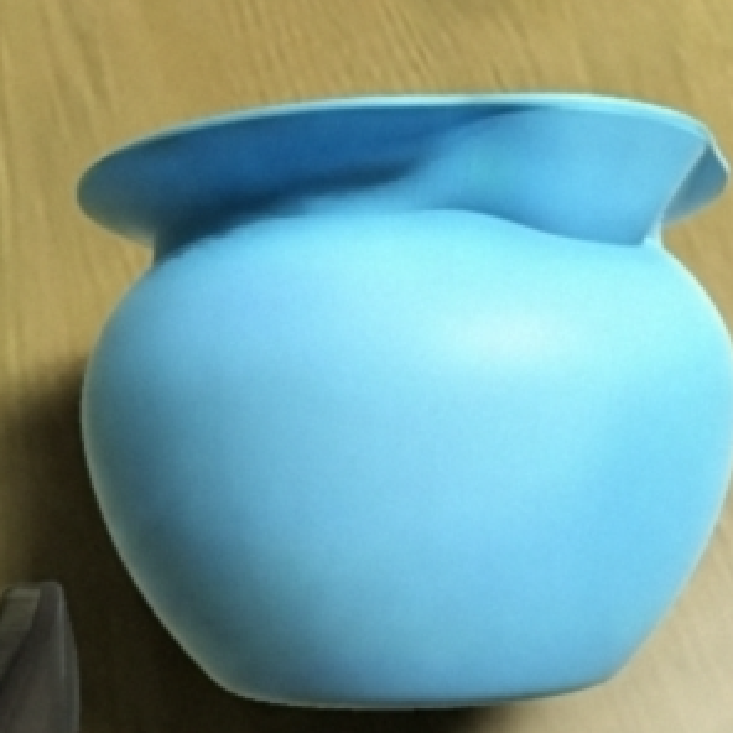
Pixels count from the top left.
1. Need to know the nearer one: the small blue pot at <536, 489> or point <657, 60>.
the small blue pot at <536, 489>
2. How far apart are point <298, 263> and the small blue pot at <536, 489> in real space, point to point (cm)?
4.1 cm
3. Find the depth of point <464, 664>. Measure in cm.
16.6 cm
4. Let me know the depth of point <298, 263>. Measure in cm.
16.4 cm
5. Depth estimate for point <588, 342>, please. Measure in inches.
6.3 in
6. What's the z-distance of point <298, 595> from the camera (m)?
0.163 m
